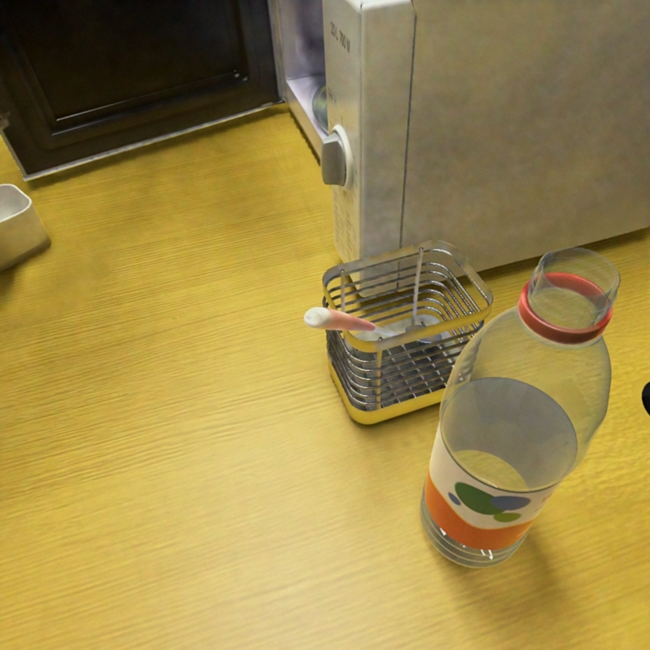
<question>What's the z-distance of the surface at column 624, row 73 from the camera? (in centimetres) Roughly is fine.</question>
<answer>38</answer>
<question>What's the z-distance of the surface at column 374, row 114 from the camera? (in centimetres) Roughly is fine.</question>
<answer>34</answer>
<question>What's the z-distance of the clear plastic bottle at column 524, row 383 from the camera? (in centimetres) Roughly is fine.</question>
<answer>19</answer>
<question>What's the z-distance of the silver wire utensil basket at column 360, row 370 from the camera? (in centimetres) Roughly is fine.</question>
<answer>35</answer>
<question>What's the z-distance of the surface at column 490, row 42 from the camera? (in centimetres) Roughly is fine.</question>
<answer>33</answer>
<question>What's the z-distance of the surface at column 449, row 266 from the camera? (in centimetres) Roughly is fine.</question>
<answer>47</answer>
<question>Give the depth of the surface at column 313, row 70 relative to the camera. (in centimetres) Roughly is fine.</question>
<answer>71</answer>
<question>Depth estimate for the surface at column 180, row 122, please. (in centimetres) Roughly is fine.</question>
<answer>69</answer>
